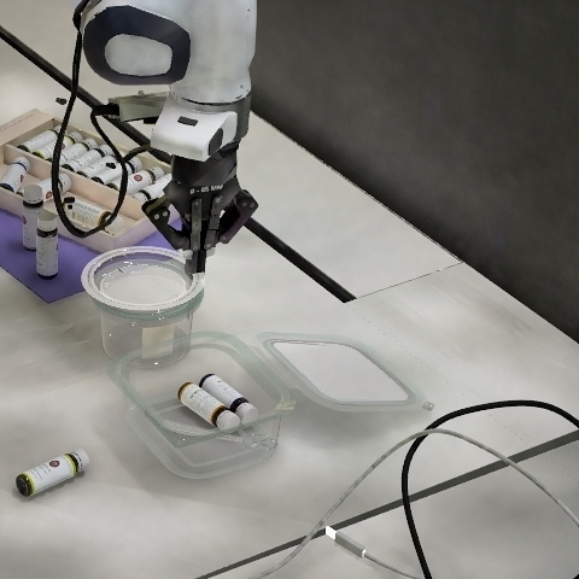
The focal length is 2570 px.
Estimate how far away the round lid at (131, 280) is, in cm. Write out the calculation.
Physical size ≈ 13.4 cm
Edge pixels: (81, 280), (204, 280)
Size in pixels = 204 − 81 = 123 px
Depth = focal length × physical size ÷ size in pixels = 2570 × 13.4 ÷ 123 = 280.0 cm
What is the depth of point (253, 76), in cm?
333.6
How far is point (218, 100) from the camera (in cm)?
265.4
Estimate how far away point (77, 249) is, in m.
2.999
